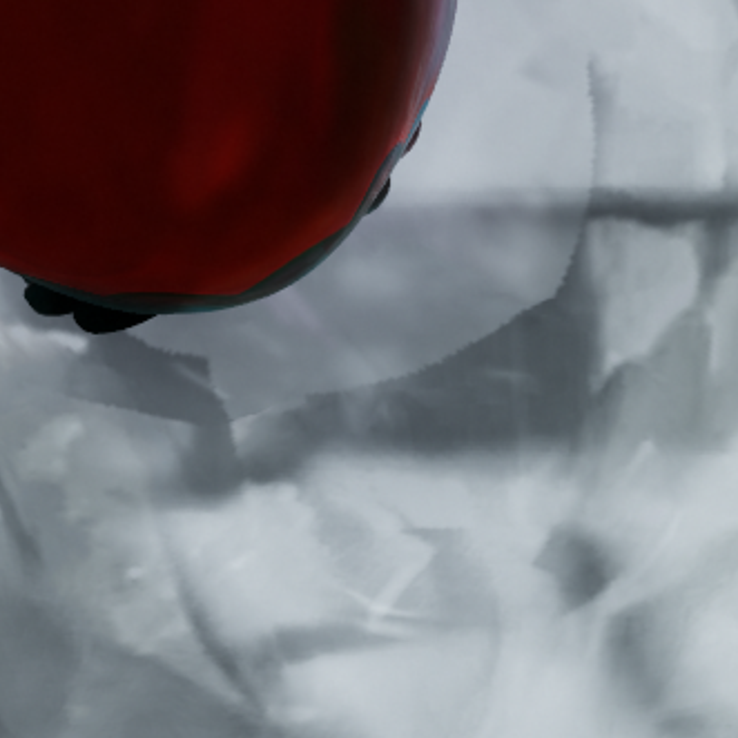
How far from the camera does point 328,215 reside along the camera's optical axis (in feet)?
0.470

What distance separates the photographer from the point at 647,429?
0.661 ft

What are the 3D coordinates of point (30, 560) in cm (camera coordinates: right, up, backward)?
(-3.4, -1.9, -20.2)

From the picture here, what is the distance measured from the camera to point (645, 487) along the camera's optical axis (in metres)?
0.205

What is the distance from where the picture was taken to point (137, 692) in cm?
21.7

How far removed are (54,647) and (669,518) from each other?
65 mm

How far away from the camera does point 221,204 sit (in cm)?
13.5

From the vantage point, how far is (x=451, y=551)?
0.209 m

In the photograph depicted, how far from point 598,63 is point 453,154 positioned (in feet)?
0.051

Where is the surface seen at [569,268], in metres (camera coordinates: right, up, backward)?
(0.019, 0.009, -0.188)

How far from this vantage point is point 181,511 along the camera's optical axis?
200mm

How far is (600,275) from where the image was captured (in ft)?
0.619

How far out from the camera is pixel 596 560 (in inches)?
8.28

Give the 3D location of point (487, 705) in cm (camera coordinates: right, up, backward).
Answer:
(1.3, -3.6, -21.9)
